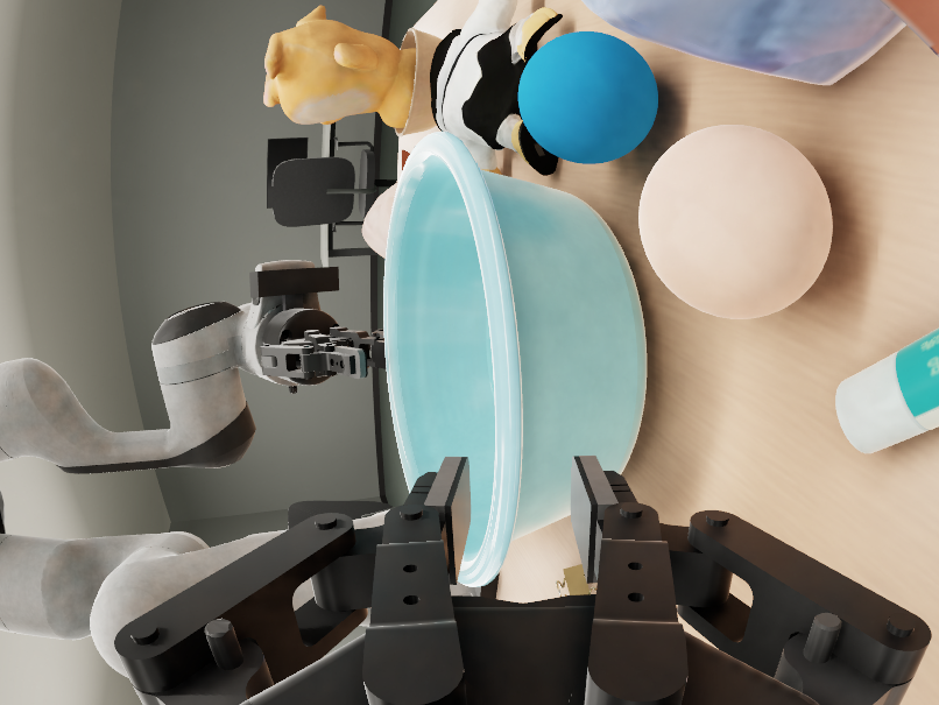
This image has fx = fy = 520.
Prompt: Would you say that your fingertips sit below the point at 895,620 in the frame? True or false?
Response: false

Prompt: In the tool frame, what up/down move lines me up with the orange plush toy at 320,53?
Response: 0.263 metres up

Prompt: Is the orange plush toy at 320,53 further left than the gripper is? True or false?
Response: true

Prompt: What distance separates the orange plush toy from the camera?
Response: 0.351 metres

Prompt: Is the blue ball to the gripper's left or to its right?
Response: right

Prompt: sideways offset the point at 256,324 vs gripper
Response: 0.264 metres left

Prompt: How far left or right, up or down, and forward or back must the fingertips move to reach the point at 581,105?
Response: 0.024 metres right, 0.131 metres up, 0.063 metres forward

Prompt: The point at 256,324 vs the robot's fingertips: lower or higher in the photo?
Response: higher

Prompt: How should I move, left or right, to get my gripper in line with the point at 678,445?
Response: right

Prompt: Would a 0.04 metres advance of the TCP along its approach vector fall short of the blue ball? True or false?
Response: true

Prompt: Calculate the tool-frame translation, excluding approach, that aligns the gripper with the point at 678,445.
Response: 0.071 metres right, 0.012 metres down

